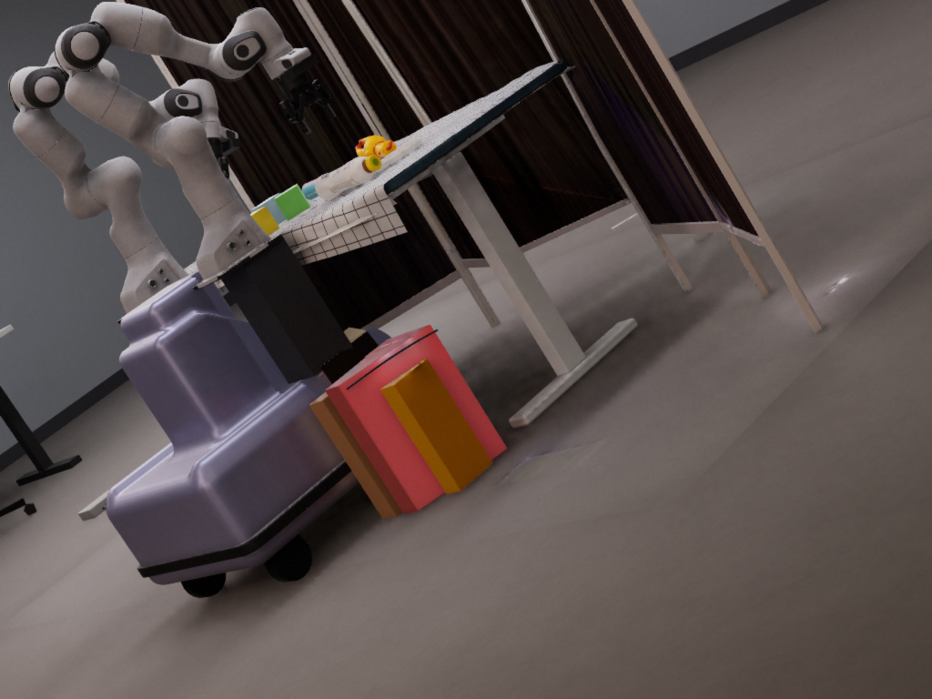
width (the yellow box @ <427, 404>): 14 cm
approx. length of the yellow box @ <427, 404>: 31 cm
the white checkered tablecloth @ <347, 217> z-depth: 441 cm
